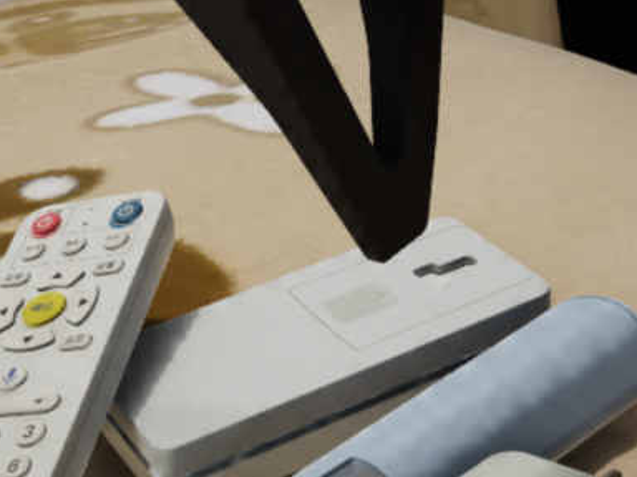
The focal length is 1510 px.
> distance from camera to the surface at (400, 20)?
9.6 in.
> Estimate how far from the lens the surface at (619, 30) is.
61.6 in.
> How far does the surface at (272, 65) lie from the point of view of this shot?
8.6 in.
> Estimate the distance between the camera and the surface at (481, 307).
14.6 in.
